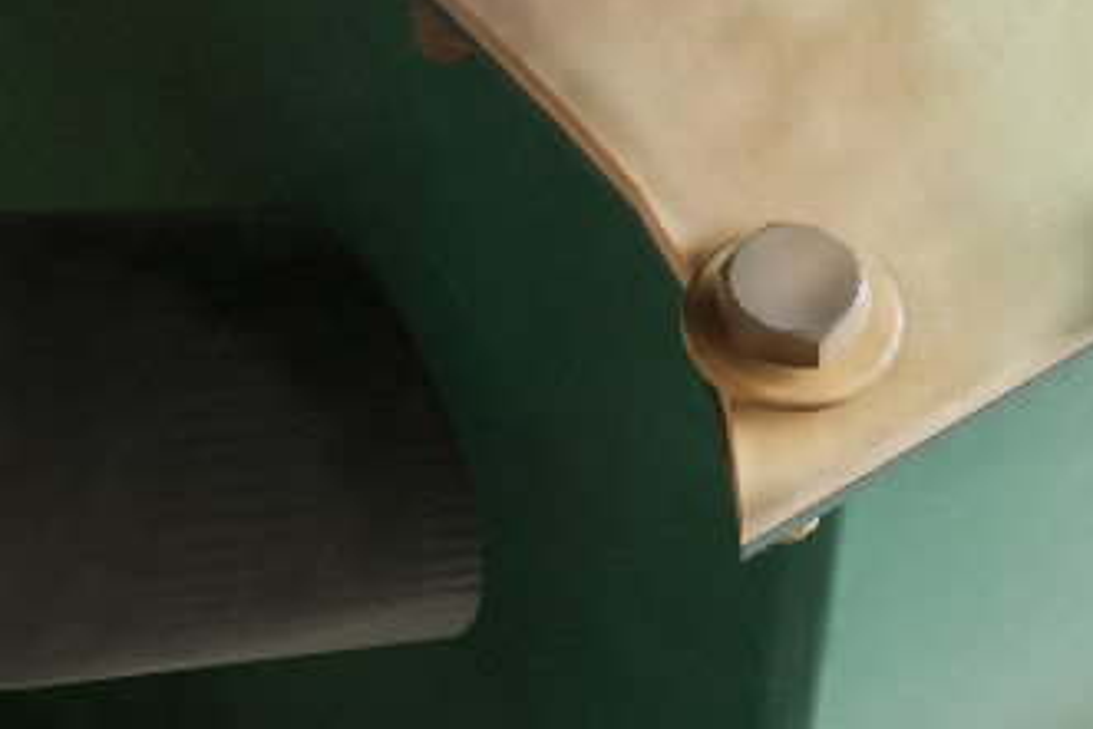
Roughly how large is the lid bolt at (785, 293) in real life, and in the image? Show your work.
True span ~ 1.6 cm
Endpoints: (720, 284), (871, 306)
Apparent span = sqrt((871 - 720)**2 + (306 - 284)**2) = 153 px
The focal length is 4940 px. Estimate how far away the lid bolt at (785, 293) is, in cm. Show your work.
Distance from the camera = focal length * true span / apparent span = 4940 * 1.6 / 153 = 51.7 cm
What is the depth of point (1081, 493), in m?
0.670
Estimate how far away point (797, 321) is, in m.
0.522
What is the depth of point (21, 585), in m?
0.668
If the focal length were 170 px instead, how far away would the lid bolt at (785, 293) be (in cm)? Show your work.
Distance from the camera = focal length * true span / apparent span = 170 * 1.6 / 153 = 1.8 cm
